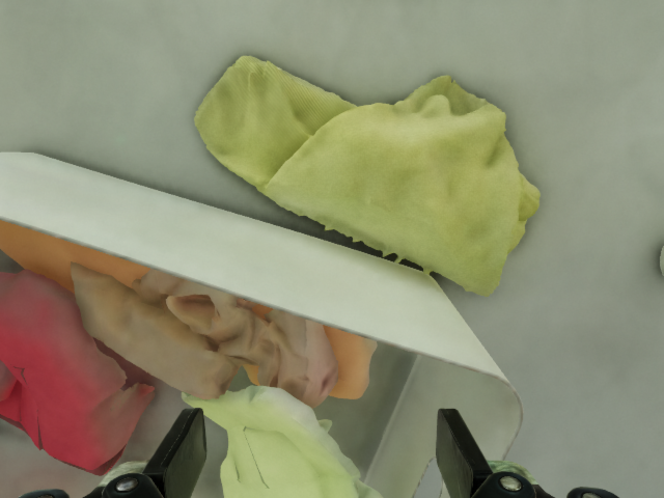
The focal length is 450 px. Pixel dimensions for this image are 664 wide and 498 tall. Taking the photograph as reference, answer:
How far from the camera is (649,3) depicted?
304mm

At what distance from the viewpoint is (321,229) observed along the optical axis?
0.360 meters

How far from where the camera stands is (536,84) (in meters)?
0.322

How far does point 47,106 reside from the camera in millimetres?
343

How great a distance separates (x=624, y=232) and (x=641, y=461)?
0.219 metres

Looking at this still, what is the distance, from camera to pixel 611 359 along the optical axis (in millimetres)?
379

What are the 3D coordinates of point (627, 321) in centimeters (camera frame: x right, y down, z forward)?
(24.3, 5.9, 36.9)

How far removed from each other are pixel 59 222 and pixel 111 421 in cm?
20.3

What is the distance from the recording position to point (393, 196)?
0.962ft

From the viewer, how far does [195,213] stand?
31.5cm

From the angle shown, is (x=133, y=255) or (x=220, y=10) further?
(x=220, y=10)

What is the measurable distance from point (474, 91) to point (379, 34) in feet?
0.263

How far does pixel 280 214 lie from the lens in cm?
35.8

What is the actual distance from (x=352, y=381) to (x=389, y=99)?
20.7 cm

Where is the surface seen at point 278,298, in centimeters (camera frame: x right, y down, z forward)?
(-2.6, 2.4, 21.6)

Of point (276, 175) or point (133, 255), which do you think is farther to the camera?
point (276, 175)

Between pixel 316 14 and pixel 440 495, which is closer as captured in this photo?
pixel 440 495

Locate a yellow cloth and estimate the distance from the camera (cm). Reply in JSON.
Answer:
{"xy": [385, 188], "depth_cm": 29.0}

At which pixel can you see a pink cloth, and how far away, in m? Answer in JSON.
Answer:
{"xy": [45, 390], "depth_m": 0.322}
